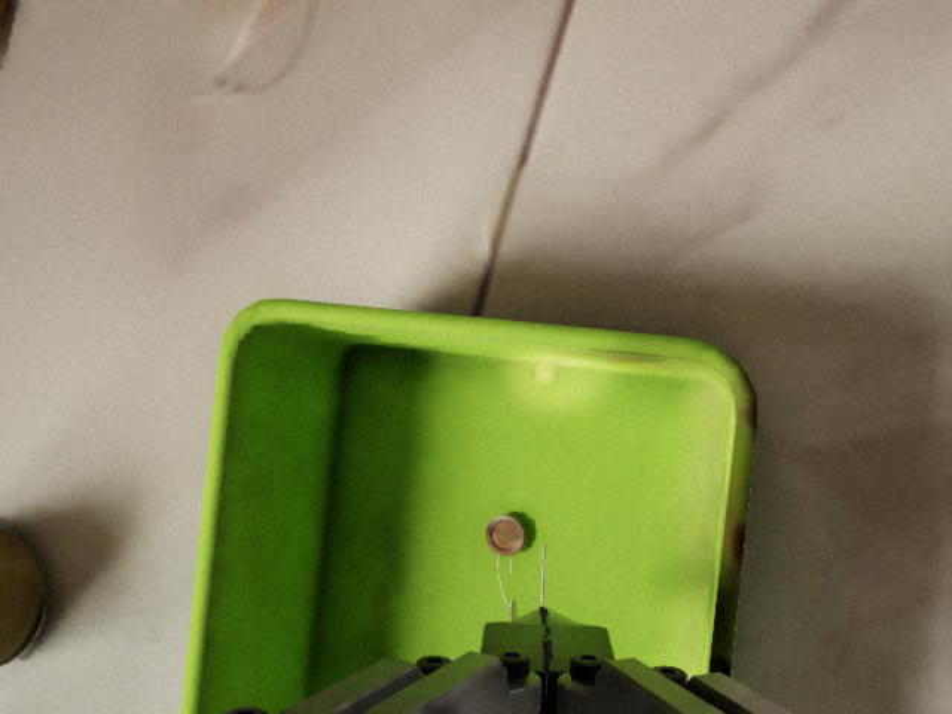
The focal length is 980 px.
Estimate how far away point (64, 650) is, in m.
0.31
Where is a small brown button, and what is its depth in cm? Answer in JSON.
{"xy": [512, 533], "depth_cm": 25.9}
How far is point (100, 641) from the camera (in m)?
0.30
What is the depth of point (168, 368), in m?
0.30
